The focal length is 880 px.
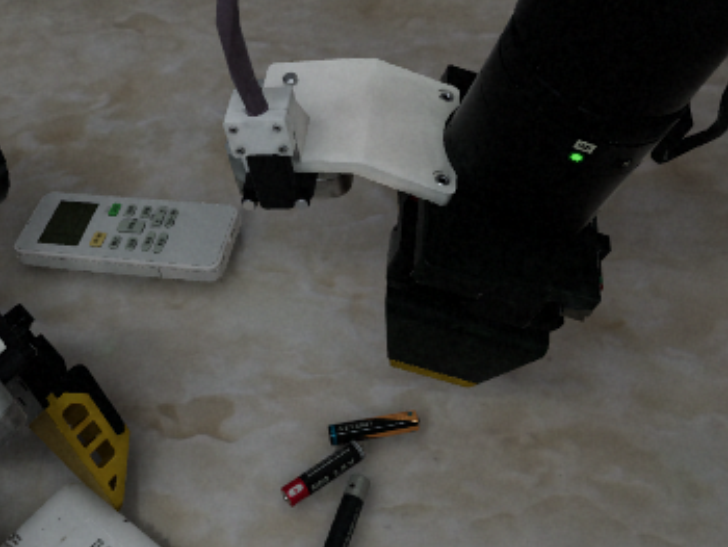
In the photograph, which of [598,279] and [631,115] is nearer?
[631,115]

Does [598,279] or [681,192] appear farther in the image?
[681,192]

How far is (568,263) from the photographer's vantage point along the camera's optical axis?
29.3 centimetres

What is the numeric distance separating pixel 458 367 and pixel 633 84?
129 millimetres

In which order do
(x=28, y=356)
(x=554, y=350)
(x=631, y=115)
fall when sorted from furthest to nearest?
1. (x=554, y=350)
2. (x=28, y=356)
3. (x=631, y=115)

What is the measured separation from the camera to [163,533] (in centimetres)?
40.1

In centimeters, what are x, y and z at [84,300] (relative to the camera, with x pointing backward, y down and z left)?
(-49.9, 1.6, 16.2)

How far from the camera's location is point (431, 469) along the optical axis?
16.52 inches

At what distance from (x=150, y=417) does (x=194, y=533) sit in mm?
70

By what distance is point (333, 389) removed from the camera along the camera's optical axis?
17.76 inches

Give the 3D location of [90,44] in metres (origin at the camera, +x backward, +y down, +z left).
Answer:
(-0.685, -0.185, 0.220)

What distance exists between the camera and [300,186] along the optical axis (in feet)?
0.937

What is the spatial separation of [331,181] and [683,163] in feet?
1.073

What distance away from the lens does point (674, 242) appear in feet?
1.675

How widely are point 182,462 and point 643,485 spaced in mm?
212

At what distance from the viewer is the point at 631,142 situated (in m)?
0.255

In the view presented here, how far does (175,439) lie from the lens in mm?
434

